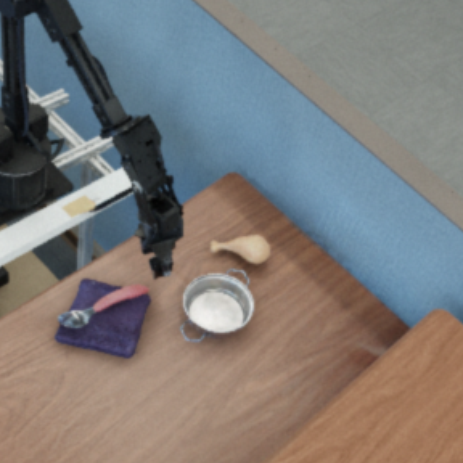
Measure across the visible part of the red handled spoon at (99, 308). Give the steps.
Actual span ≈ 12.8 cm
Edge pixels: (62, 324), (147, 288)
Apparent span = sqrt((147 - 62)^2 + (324 - 288)^2) = 92 px
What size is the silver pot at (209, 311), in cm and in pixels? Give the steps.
Actual span ≈ 10.0 cm
Edge pixels: (184, 313), (252, 298)
Apparent span = sqrt((252 - 184)^2 + (313 - 298)^2) = 70 px
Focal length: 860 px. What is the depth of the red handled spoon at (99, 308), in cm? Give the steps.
Depth = focal length * actual span / apparent span = 860 * 12.8 / 92 = 119.7 cm
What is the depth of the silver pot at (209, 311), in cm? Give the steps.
Depth = focal length * actual span / apparent span = 860 * 10.0 / 70 = 122.9 cm
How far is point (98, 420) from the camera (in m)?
1.08
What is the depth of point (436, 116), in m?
2.56
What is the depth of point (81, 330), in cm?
113.8
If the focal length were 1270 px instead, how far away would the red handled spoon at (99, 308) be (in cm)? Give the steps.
Depth = focal length * actual span / apparent span = 1270 * 12.8 / 92 = 176.7 cm
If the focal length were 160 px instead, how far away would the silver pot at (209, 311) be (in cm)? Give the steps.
Depth = focal length * actual span / apparent span = 160 * 10.0 / 70 = 22.9 cm
